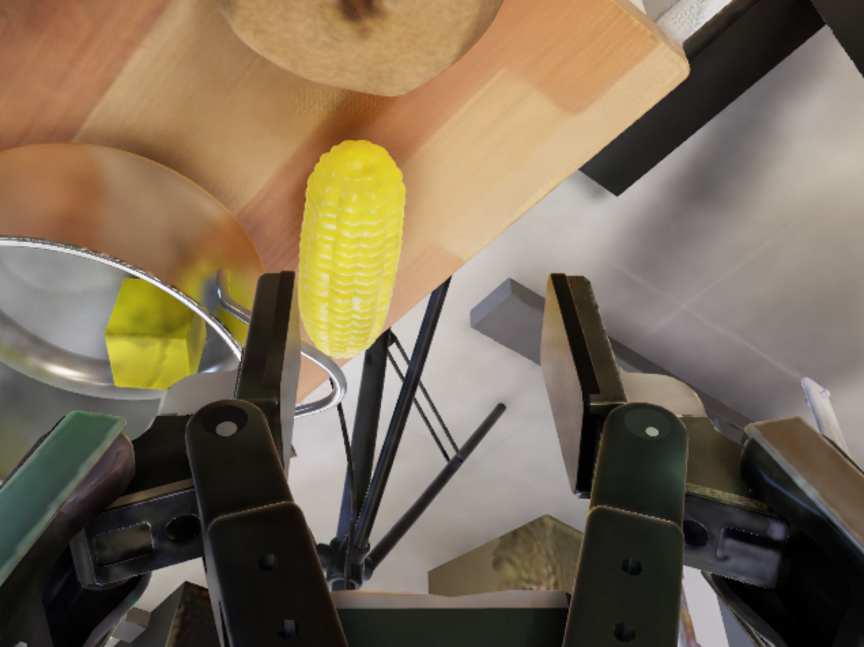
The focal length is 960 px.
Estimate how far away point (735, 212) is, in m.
1.061
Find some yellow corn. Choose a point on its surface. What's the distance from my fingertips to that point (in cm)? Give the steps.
Where the fingertips would meet: pixel (421, 314), depth: about 18.5 cm
Yellow corn: pixel (350, 272), depth: about 31.0 cm
Forward = object depth - fingertip depth = 31.0 - 18.5 = 12.5 cm
Right of the fingertips: about -1.8 cm
Down from the fingertips: about -0.4 cm
Straight-line distance = sqrt(forward^2 + right^2 + down^2) = sqrt(12.5^2 + (-1.8)^2 + (-0.4)^2) = 12.6 cm
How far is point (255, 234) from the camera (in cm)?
34.6
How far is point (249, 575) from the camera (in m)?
0.109
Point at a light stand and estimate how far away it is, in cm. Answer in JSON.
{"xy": [344, 551], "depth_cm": 80.8}
